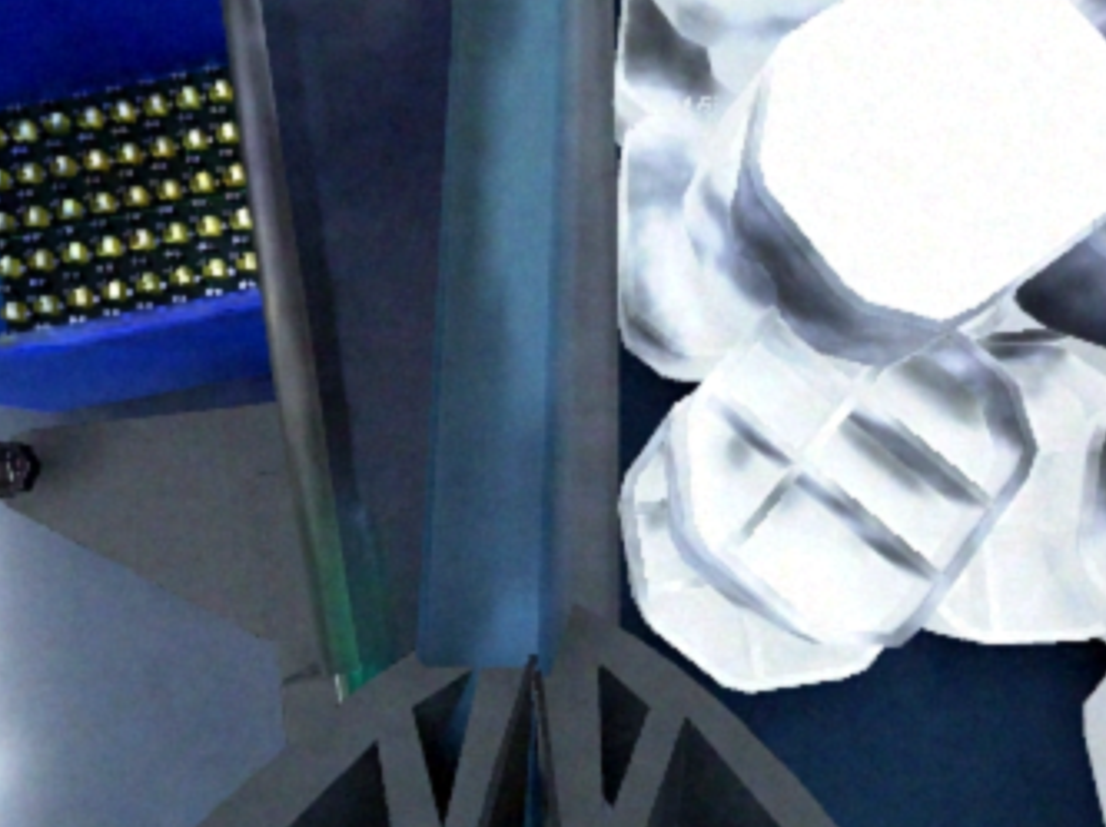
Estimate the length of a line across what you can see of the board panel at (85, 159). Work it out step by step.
Physical size ≈ 16.0 cm
Edges: (73, 96), (98, 222)
Size in the image = √((98 - 73)² + (222 - 96)²) = 128 px
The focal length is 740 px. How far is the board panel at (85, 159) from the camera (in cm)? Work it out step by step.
Depth = focal length · physical size / size in the image = 740 · 16.0 / 128 = 92.5 cm
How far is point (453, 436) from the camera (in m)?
0.062
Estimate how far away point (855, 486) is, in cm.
9.7
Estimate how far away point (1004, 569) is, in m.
0.115
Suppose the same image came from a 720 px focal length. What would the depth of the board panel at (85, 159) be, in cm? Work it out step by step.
Depth = focal length · physical size / size in the image = 720 · 16.0 / 128 = 90.0 cm
